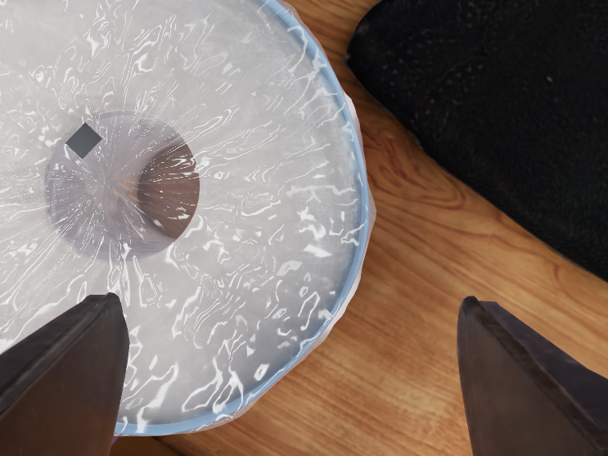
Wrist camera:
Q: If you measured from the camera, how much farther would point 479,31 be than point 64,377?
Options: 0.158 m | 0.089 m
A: 0.158 m
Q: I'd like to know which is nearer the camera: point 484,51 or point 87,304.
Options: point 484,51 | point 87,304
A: point 87,304
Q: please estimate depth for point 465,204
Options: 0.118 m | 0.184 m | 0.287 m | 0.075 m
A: 0.287 m
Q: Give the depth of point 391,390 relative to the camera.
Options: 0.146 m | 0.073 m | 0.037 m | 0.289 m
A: 0.289 m
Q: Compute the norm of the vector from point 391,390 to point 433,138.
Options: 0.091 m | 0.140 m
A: 0.091 m
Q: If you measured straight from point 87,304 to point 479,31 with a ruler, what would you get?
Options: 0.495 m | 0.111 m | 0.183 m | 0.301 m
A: 0.183 m
